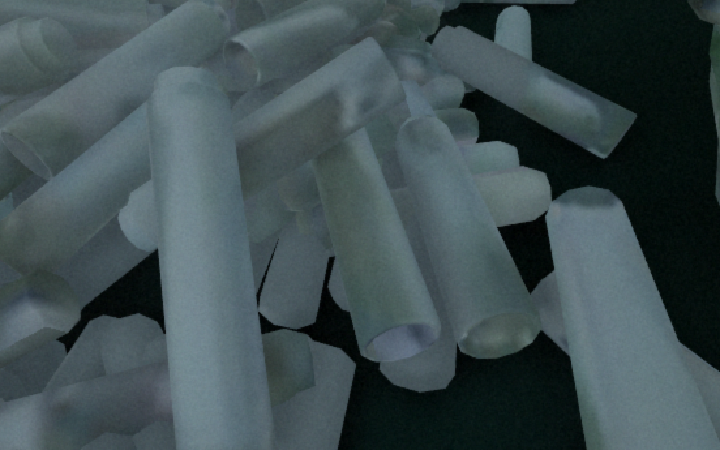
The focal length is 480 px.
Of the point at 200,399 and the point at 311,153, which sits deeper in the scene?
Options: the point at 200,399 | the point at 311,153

the point at 311,153

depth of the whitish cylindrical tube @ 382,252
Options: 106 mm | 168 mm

106 mm

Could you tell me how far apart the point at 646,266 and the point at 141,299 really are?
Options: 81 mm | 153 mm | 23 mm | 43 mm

153 mm

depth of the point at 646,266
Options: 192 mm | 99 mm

99 mm

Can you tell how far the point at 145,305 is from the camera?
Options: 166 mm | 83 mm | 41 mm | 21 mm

166 mm

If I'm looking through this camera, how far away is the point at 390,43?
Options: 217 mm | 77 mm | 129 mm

217 mm

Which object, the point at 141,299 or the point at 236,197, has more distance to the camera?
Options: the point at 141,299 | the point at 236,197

the point at 141,299

